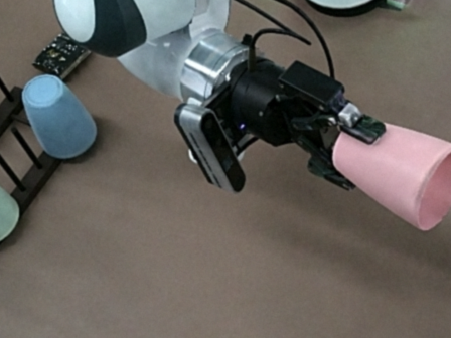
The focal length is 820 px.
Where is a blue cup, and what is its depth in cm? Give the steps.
Position in the image: (52, 127)
Endpoints: (34, 78), (79, 153)
Size in pixels = √((79 − 34)² + (153 − 78)²) = 87 px
Actual size ≈ 11.8 cm
Depth = focal length × actual size / size in pixels = 820 × 11.8 / 87 = 111.2 cm
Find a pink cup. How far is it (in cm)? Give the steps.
Position in the image: (432, 163)
Endpoints: (379, 203), (415, 130)
Size in pixels = √((415 − 379)² + (203 − 130)²) = 81 px
Actual size ≈ 7.2 cm
Depth = focal length × actual size / size in pixels = 820 × 7.2 / 81 = 72.9 cm
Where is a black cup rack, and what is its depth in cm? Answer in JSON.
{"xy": [11, 114], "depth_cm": 117.9}
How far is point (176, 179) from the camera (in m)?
1.120
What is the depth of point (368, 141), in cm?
71.6
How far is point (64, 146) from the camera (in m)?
1.106
